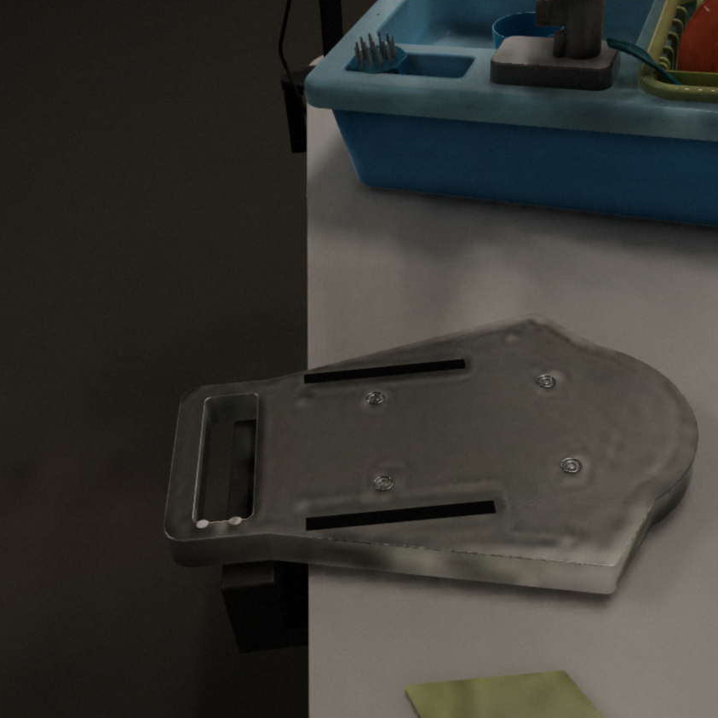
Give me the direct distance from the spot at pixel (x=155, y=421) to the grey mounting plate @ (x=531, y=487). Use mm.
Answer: around 1170 mm
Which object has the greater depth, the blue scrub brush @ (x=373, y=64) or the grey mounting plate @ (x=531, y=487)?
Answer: the blue scrub brush
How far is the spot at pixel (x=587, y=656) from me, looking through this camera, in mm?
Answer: around 447 mm
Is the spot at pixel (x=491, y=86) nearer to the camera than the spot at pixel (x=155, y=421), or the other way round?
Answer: the spot at pixel (x=491, y=86)
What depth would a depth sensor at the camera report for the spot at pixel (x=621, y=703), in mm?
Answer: around 427 mm
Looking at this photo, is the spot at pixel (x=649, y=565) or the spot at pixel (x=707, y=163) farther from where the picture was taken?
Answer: the spot at pixel (x=707, y=163)
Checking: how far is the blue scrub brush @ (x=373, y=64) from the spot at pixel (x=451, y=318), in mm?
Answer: around 214 mm
